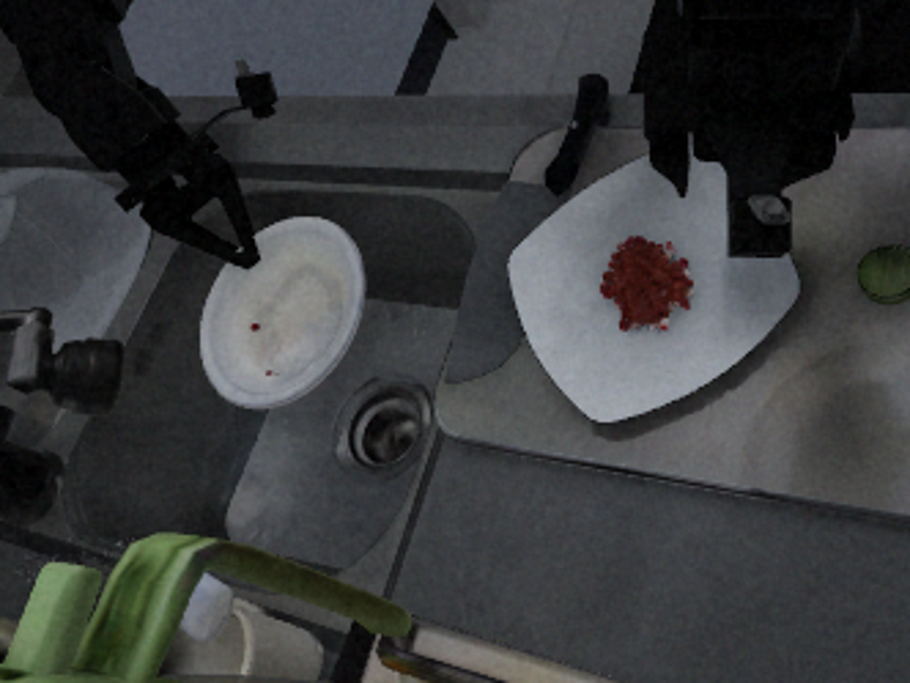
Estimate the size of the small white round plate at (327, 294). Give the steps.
True size ≈ 15.0 cm
Opposite edges: (211, 385), (353, 243)
Size in the image = √((353 − 211)² + (385 − 243)²) = 201 px
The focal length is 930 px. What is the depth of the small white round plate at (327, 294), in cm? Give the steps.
Depth = focal length × true size ÷ size in the image = 930 × 15.0 ÷ 201 = 69.4 cm
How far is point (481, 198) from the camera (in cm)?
78.9
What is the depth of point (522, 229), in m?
0.725
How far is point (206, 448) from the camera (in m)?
0.954
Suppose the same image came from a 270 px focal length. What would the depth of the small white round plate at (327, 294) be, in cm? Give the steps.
Depth = focal length × true size ÷ size in the image = 270 × 15.0 ÷ 201 = 20.1 cm
